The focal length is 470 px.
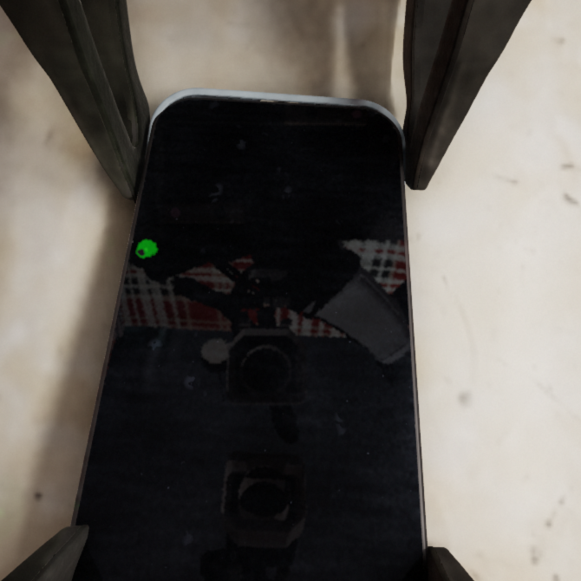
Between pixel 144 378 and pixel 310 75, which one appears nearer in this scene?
pixel 144 378

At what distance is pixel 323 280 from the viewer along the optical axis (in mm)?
115

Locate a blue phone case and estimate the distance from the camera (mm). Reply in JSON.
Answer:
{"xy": [345, 101], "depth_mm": 138}

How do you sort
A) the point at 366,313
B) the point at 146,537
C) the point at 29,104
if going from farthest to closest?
the point at 29,104
the point at 366,313
the point at 146,537

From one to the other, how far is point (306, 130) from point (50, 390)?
4.19 inches

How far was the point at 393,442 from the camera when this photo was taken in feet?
0.330

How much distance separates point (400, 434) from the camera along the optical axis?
0.101m

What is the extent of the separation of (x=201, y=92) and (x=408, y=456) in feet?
0.367

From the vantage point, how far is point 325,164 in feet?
0.424

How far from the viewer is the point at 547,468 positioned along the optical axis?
0.463 ft

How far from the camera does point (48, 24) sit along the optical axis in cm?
9.5

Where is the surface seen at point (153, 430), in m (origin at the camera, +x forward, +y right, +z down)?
(0.099, -0.029, 0.030)

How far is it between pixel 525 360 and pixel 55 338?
0.466 ft

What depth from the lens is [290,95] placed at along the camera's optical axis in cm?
13.7

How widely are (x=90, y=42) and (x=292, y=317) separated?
7.8cm

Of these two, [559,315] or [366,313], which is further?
[559,315]

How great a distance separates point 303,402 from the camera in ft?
0.337

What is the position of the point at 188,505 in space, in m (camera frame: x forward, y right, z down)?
(0.093, -0.021, 0.043)
